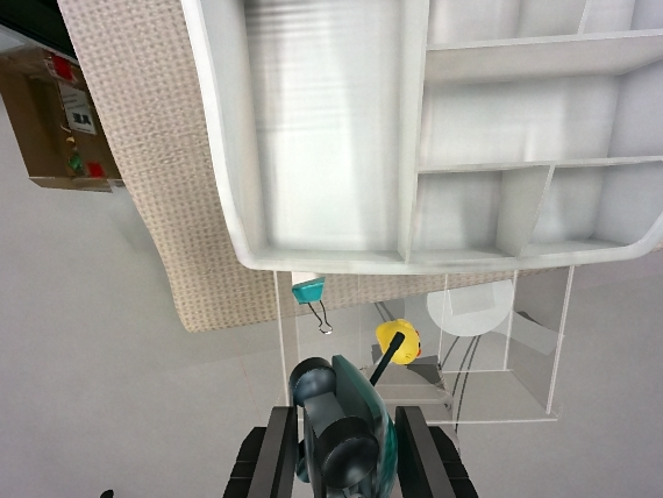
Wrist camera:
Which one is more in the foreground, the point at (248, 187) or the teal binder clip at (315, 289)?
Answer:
The point at (248, 187).
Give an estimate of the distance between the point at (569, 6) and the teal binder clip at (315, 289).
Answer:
20.5 cm.
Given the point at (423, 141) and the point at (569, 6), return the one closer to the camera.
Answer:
The point at (569, 6).
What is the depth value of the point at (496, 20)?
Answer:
13.6 cm.
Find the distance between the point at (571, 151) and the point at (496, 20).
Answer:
8.0 cm.
